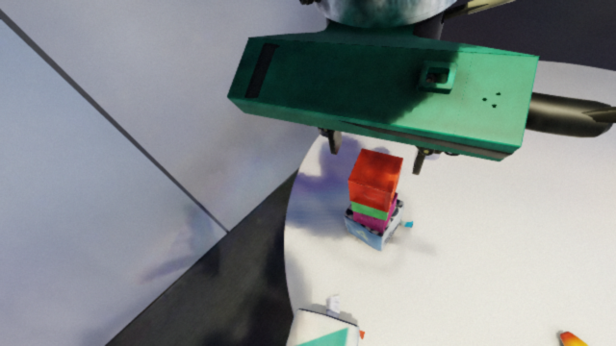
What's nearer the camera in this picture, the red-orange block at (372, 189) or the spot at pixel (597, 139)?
Going with the red-orange block at (372, 189).
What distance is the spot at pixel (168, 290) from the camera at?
Maybe 129.9cm.
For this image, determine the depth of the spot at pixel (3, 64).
I'd estimate 56.4cm.
